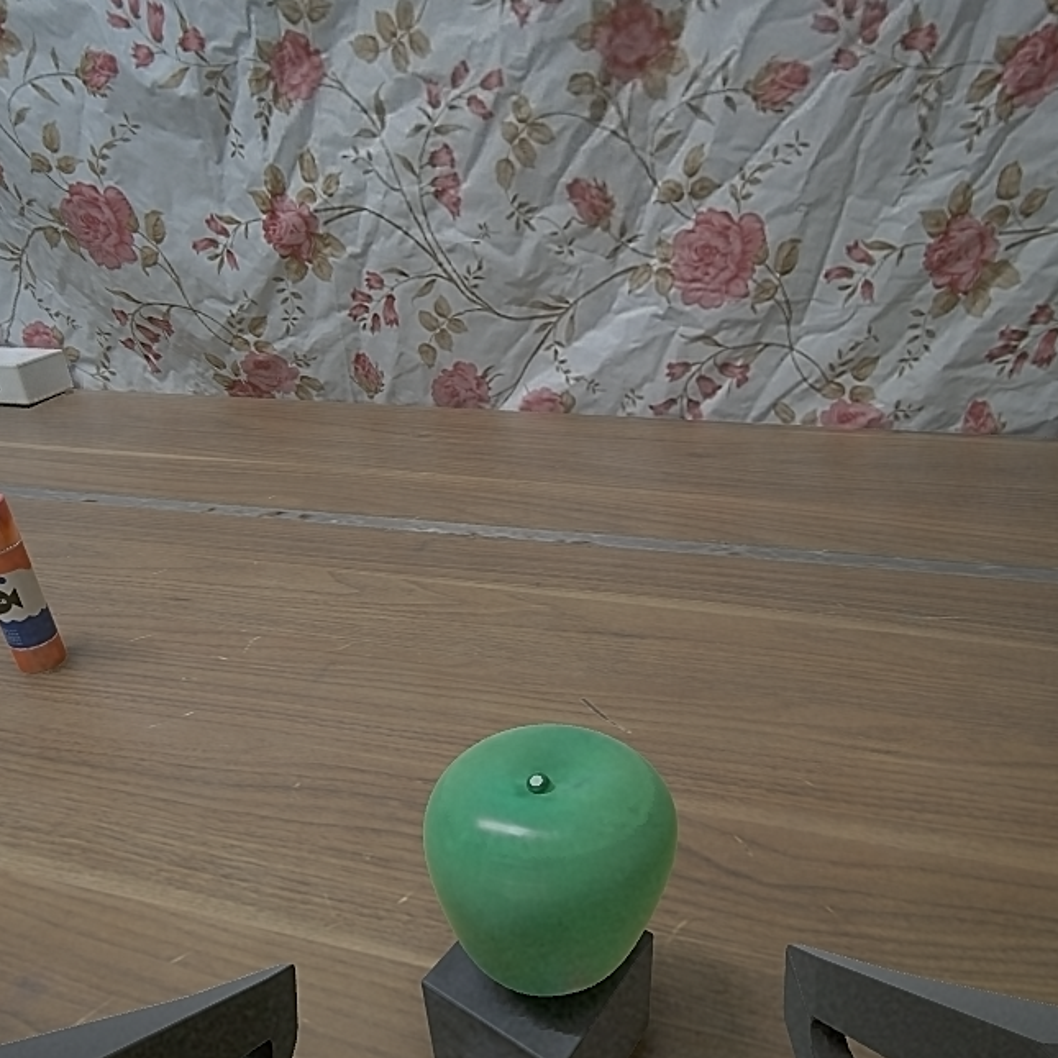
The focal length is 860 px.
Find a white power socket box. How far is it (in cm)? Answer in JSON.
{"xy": [5, 386], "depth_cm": 94.1}
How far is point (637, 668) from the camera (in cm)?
48.9
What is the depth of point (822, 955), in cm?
14.1
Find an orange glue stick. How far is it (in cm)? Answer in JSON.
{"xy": [2, 578], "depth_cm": 47.5}
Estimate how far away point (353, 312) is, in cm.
85.2
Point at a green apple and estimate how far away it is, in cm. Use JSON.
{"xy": [537, 858], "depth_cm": 21.8}
